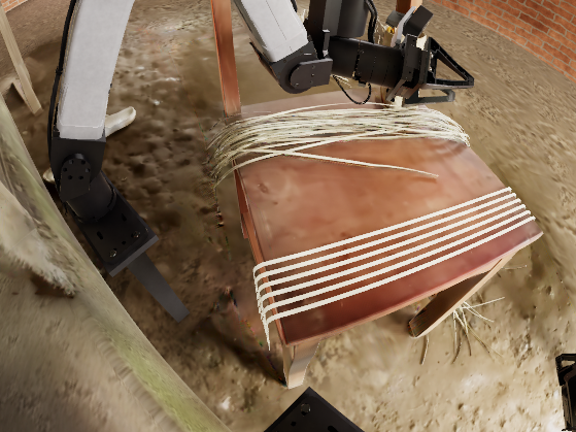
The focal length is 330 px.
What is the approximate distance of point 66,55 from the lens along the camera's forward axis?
24.0 cm

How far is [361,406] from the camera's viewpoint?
708mm

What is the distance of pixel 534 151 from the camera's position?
4.003 ft

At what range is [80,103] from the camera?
273 millimetres

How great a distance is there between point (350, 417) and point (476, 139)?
3.784 ft

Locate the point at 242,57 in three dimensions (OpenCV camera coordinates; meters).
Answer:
(-0.217, -0.780, 1.492)

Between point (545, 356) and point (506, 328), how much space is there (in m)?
0.18

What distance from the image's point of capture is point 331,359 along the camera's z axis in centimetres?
77.5

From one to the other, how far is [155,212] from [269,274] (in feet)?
2.40

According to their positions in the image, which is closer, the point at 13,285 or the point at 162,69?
the point at 13,285

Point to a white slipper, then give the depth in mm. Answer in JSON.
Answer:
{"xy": [128, 115], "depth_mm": 1192}

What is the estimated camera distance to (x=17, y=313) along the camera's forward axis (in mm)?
445

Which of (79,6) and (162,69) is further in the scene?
(162,69)

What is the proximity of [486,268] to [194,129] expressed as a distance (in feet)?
3.57

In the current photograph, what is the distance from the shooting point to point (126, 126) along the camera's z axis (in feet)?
3.92

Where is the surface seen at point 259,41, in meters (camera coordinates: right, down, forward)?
(-0.029, -0.186, 0.320)

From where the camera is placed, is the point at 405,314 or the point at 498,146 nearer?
the point at 405,314

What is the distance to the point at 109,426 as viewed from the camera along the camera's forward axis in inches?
14.48
